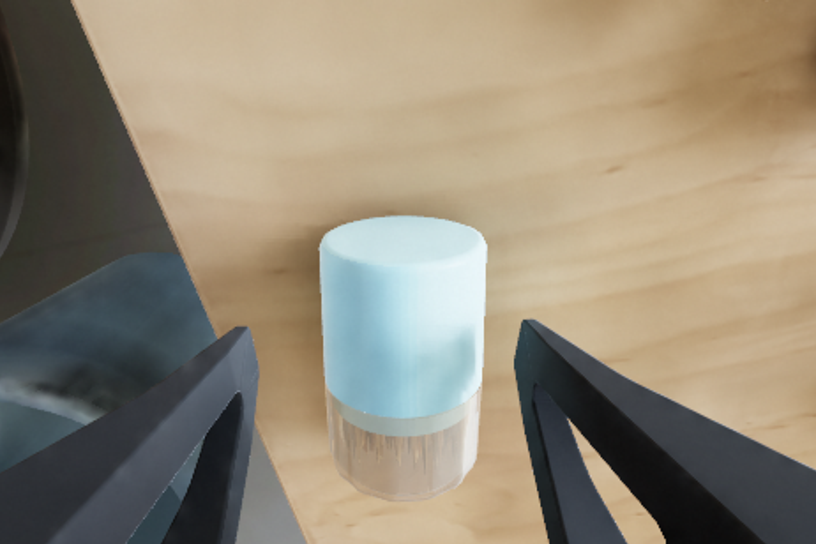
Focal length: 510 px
For a two-finger grasp, how wide is the clear container near (394, 271) in centimetres? Digits only.
Answer: 3.9
